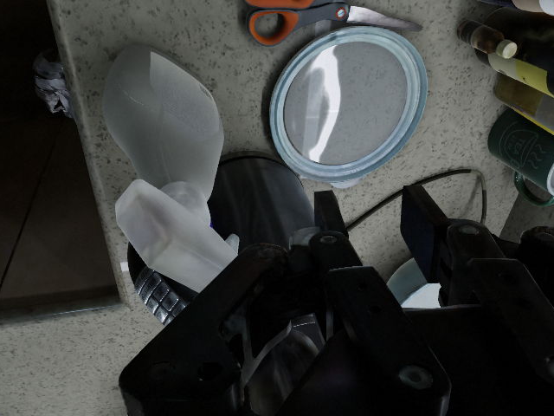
Going by depth from the camera, is the power cord near [421, 182] the nearer one relative to the clear spray bottle near [157, 132]? (yes/no)
Answer:
No
Is the light blue lid near [353, 129] at less than 0.2m from the camera? (yes/no)
Answer:
No
Give me the direct distance from the clear spray bottle near [157, 132] to the point at [464, 273].
Answer:
Around 0.231m, point to point.
From where this photo was taken, how far away is the point at [395, 137]?
Answer:
Its depth is about 0.526m.
how much further back is the point at [226, 209] compared to the point at [492, 256]
Answer:
About 0.307m further away.
What's the depth of the point at [464, 273] in this frame?
Answer:
0.108m, roughly.
So how far away from us is the point at [368, 337] in this picture?
Answer:
Looks like 0.081m.
Estimate how far from the lens the point at [18, 16] is.
Answer:
1.079m from the camera.
